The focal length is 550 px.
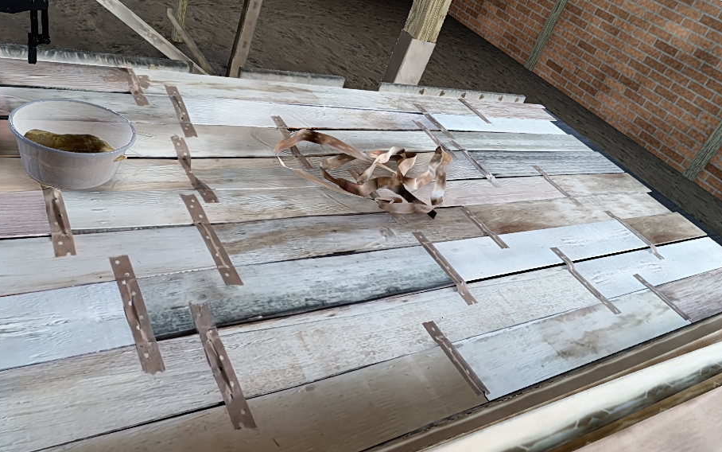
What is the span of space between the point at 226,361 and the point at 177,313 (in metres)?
0.07

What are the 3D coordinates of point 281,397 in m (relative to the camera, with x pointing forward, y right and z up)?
(0.480, -0.069, -0.149)

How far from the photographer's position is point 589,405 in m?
0.51

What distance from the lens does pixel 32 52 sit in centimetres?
62.9

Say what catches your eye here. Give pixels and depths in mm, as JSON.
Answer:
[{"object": "clear plastic tub", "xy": [64, 173], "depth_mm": 574}, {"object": "stop bar", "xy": [96, 60], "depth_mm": 823}]

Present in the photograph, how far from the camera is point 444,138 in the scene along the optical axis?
3.408 feet

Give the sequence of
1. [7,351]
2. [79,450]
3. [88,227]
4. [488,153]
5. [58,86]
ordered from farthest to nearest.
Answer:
[488,153]
[58,86]
[88,227]
[7,351]
[79,450]

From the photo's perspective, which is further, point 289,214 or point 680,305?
point 680,305

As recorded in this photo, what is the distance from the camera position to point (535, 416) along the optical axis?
467 millimetres

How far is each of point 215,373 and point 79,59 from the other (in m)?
0.58

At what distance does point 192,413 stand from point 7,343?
15.3 cm

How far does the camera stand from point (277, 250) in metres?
0.62

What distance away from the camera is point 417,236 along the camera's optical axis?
28.87 inches

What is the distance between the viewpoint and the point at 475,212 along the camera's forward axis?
2.768ft

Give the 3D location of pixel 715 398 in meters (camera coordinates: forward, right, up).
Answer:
(0.574, 0.376, -0.183)

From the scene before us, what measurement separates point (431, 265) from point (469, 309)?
75 millimetres

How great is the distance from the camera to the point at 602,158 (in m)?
1.23

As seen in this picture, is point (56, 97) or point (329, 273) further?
point (56, 97)
